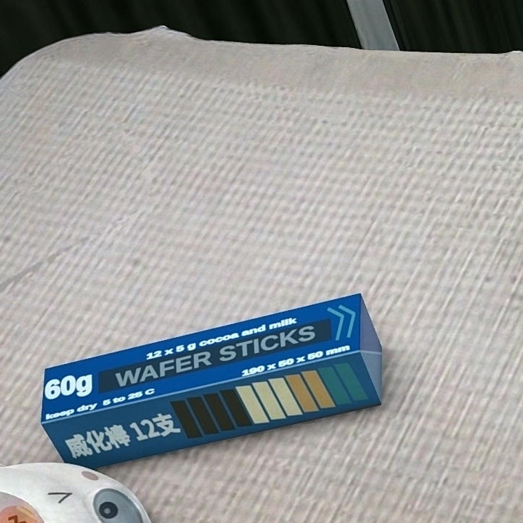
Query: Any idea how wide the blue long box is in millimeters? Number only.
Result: 69
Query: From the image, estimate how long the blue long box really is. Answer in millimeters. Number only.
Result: 214
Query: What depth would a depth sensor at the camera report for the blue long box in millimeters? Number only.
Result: 1045
